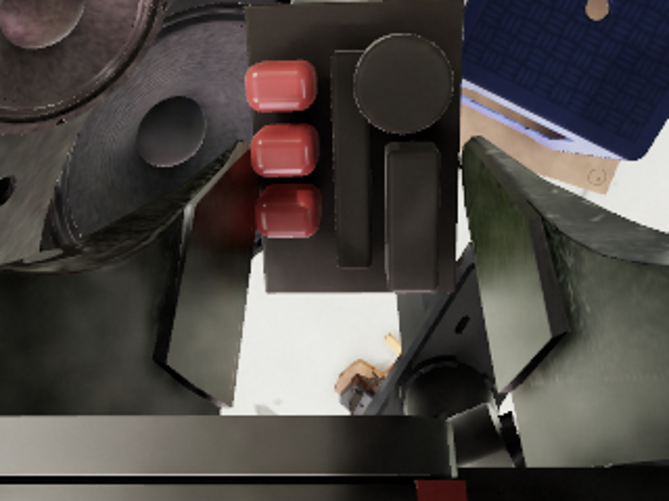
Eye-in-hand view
### Would lining up on the round speaker driver at (61, 26) mean heading right? (yes/no)
no

### Would the hand remain short of the round speaker driver at (61, 26) following a 10 cm forward move along its axis? (yes/no)
yes

